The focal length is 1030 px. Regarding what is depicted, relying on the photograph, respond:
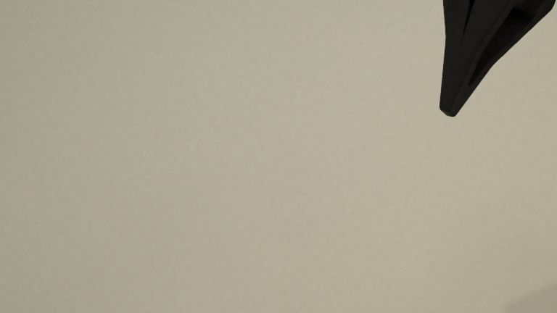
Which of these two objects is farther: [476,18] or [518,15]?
[518,15]

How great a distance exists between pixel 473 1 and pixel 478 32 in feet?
0.051

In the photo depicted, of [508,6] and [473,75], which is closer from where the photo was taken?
[508,6]

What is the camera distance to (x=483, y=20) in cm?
45.0

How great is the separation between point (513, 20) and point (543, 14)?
0.016m

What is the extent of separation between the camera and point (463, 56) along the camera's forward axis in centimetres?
45.7

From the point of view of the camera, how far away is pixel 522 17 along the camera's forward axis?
485 mm

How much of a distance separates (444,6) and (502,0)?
2.6 centimetres

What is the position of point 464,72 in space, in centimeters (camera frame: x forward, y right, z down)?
(45.8, 8.3, -3.8)

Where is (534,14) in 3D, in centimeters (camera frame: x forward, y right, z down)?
(48.2, 11.9, -6.7)

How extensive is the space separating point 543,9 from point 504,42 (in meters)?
0.025

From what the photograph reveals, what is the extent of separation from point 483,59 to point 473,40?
0.028 metres

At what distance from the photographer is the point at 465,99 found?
478mm

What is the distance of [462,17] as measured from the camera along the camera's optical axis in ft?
1.488

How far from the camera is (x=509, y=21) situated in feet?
1.594

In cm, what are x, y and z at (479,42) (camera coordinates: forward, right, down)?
(45.3, 8.8, -5.0)

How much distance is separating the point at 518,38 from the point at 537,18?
1.4cm

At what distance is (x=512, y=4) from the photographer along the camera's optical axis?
1.471 ft

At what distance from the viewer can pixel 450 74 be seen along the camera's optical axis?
0.461 m

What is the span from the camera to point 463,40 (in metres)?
0.456
